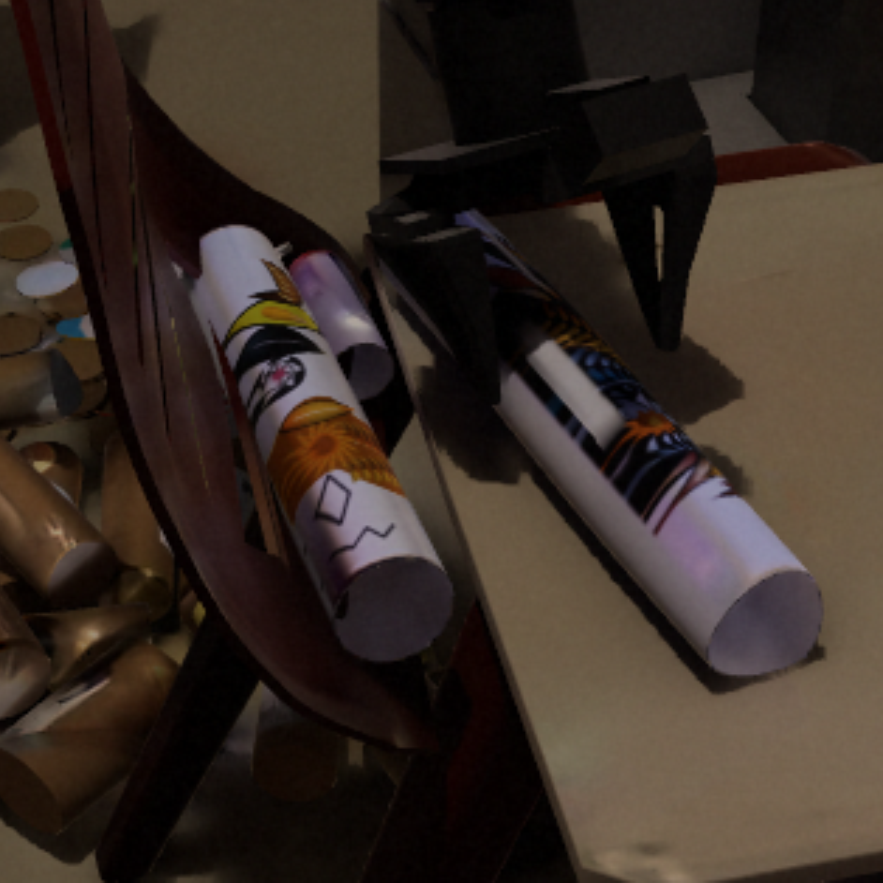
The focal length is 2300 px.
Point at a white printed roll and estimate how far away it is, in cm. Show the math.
Pixel: (721, 561)
Edge pixels: (562, 496), (663, 407)
Apparent span = sqrt((663 - 562)^2 + (496 - 407)^2) = 135 px
True span ≈ 5.1 cm
Depth = focal length * true span / apparent span = 2300 * 5.1 / 135 = 86.9 cm
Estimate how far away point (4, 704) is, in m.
1.348
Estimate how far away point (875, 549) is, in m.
0.888
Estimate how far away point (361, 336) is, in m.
0.995
